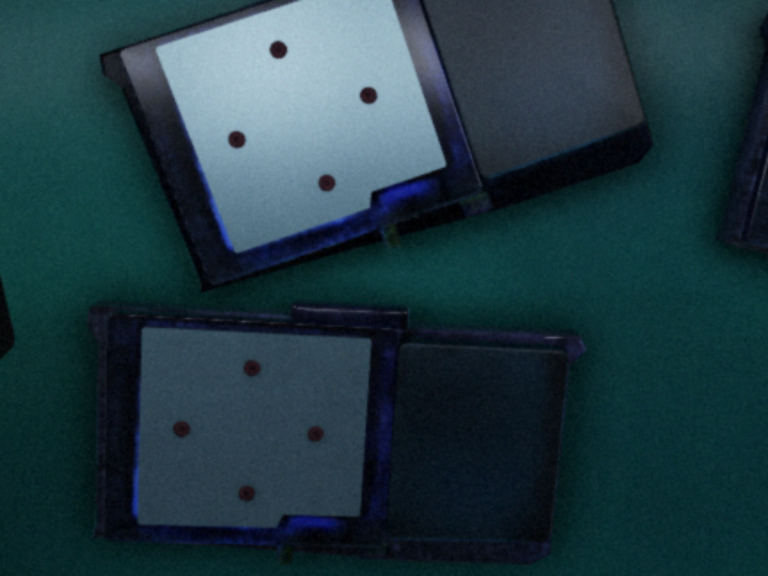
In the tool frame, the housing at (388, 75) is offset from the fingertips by 1.0 cm to the left, 0.0 cm up and 12.4 cm forward.
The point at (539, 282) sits 14.3 cm from the gripper's fingertips.
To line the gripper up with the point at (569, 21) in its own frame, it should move 3.3 cm to the right and 1.2 cm up.
